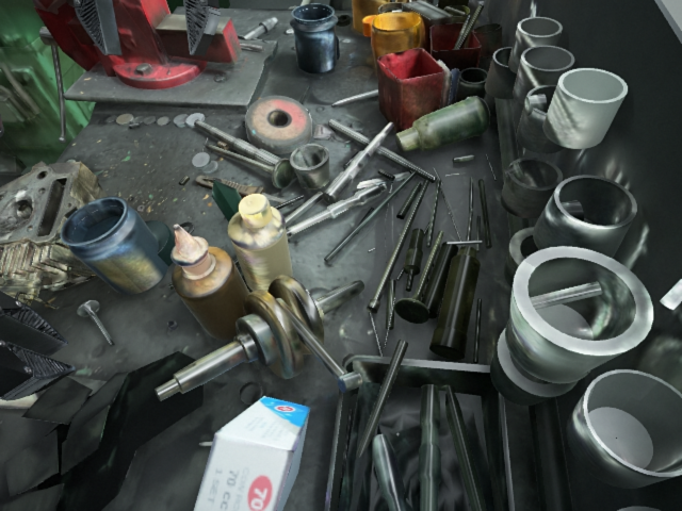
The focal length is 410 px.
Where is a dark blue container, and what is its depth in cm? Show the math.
Position in the image: (314, 28)
Opposite edges: (294, 39), (337, 36)
Size in pixels = √((337 − 294)² + (39 − 36)²) = 43 px
True size ≈ 7.3 cm
Distance = focal length × true size / size in pixels = 410 × 7.3 / 43 = 69.6 cm
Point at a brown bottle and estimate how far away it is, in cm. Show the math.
Position in the image: (225, 293)
Opposite edges: (188, 309), (243, 280)
Size in pixels = √((243 − 188)² + (309 − 280)²) = 62 px
True size ≈ 5.6 cm
Distance = focal length × true size / size in pixels = 410 × 5.6 / 62 = 37.0 cm
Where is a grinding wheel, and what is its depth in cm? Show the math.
Position in the image: (273, 124)
Opposite edges: (245, 125), (312, 125)
Size in pixels = 312 − 245 = 67 px
True size ≈ 9.8 cm
Distance = focal length × true size / size in pixels = 410 × 9.8 / 67 = 60.0 cm
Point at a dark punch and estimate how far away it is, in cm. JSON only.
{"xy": [341, 246], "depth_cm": 49.0}
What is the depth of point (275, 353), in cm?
36.5
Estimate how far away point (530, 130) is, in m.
0.324
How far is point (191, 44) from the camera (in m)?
0.412
